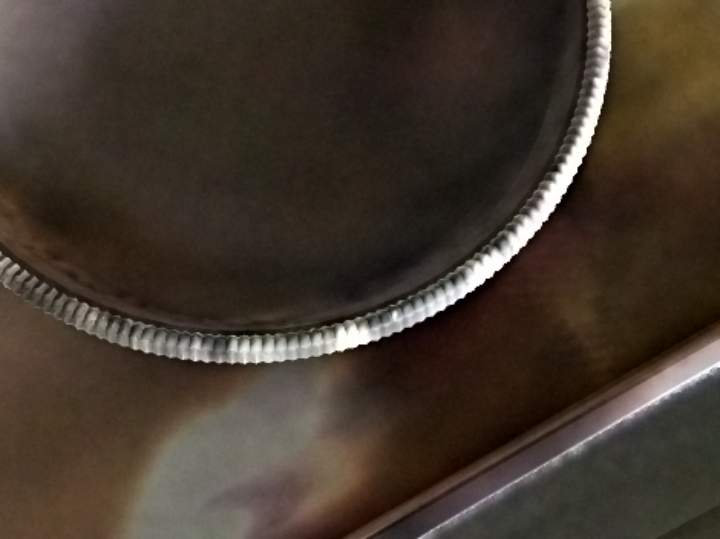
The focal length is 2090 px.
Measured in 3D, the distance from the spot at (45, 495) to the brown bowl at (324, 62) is 7.3 inches.
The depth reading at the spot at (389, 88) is 29.5 inches.
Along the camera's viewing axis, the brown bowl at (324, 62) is 29.7 inches out.
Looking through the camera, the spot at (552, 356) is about 28.5 inches away.
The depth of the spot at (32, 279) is 26.2 inches.
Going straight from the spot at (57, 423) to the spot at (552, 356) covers 6.8 inches.
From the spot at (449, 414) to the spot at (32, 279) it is 6.0 inches.
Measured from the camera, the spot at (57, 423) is 28.0 inches away.
